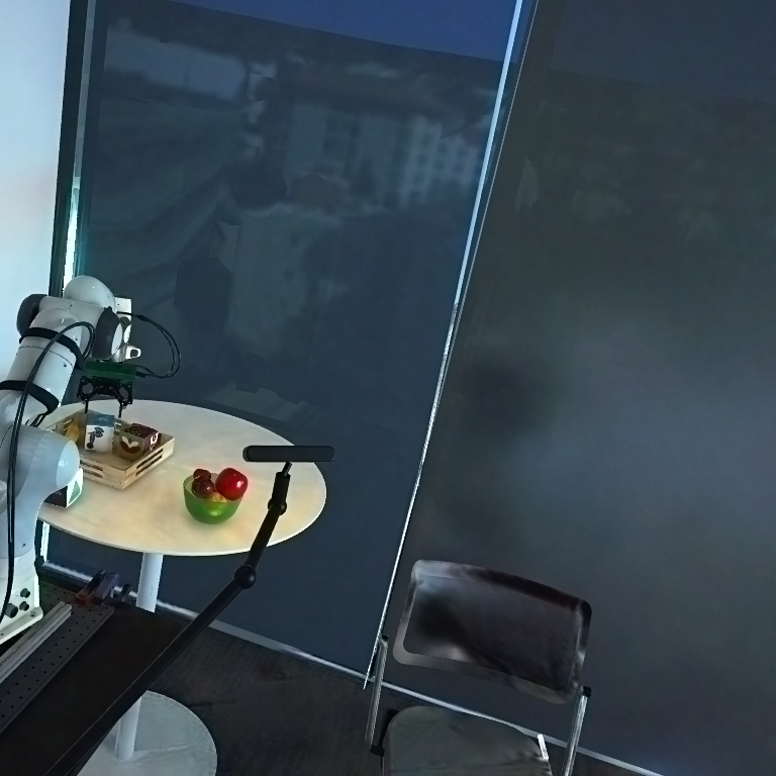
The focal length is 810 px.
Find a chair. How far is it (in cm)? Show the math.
Location: (477, 622)
Endpoints: (404, 605), (584, 652)
Size in pixels = sqrt((584 - 404)**2 + (652 - 605)**2) = 186 px
True size ~ 46.2 cm
Depth = focal length * true size / size in pixels = 810 * 46.2 / 186 = 201.2 cm
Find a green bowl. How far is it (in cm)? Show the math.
Location: (194, 506)
Endpoints: (183, 493), (234, 513)
Size in pixels = sqrt((234 - 183)**2 + (513 - 493)**2) = 55 px
True size ~ 13.3 cm
Depth = focal length * true size / size in pixels = 810 * 13.3 / 55 = 195.9 cm
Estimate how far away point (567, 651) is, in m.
2.053
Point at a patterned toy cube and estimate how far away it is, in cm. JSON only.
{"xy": [98, 440], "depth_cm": 225.4}
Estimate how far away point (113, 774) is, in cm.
255.7
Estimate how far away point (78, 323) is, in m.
1.554
